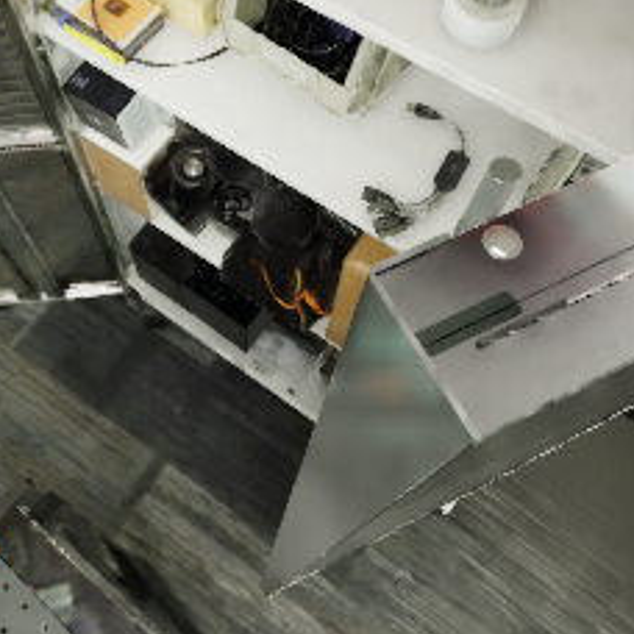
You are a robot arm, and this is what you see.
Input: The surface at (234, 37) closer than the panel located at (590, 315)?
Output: no
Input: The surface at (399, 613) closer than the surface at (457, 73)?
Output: no
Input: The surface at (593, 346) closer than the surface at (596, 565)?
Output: yes
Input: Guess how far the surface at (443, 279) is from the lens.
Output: 11 cm from the camera.
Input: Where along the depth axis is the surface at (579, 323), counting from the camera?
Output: Close to 11 cm.
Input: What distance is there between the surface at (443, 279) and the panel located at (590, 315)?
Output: It comes to 2 cm.
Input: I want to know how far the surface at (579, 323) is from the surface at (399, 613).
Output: It comes to 179 cm.
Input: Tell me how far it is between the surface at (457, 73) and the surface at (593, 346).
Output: 55 cm or so.
